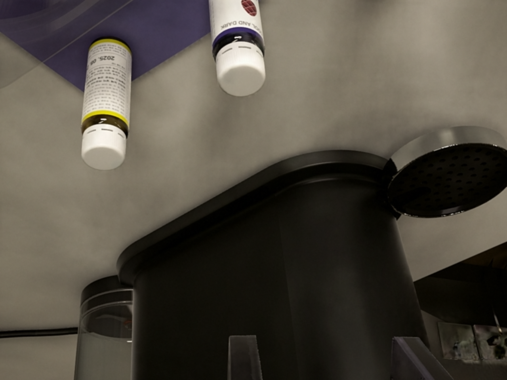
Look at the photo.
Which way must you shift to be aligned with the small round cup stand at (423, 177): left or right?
right
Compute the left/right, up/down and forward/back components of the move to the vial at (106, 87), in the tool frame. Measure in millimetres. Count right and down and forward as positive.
-85, -78, 159
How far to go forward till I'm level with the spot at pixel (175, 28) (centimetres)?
18.8
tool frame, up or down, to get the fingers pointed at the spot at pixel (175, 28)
up
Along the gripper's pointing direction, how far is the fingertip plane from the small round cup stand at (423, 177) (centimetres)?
25.1
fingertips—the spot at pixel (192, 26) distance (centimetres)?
22.2
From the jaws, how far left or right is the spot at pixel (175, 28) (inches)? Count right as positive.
-2.0
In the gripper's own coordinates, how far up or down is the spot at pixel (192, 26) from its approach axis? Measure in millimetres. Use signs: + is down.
-112
